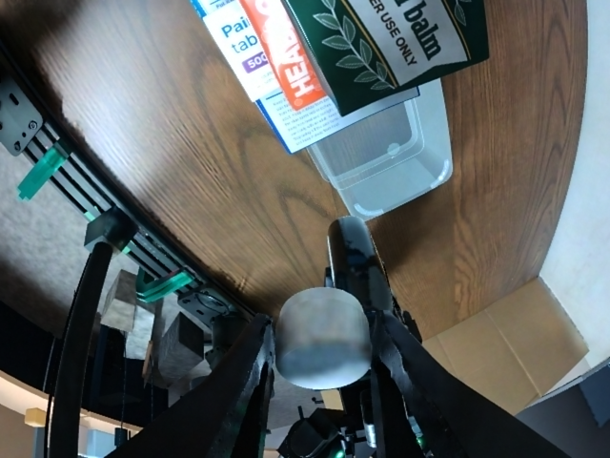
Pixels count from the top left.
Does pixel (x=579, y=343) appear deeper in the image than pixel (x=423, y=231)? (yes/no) Yes.
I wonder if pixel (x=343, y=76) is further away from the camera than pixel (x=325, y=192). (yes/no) No.
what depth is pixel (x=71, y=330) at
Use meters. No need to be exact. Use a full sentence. The distance between the lens and pixel (x=71, y=330) is 0.20 meters.
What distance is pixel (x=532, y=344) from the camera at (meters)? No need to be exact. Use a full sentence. The camera is separated from pixel (x=532, y=344) by 0.66 meters.
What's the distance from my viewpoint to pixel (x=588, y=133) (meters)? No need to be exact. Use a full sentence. Measured from the camera, pixel (x=588, y=133) is 0.37 meters away.
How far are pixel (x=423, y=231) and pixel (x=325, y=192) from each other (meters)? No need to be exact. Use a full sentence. Pixel (x=423, y=231) and pixel (x=325, y=192) are 0.20 meters apart.
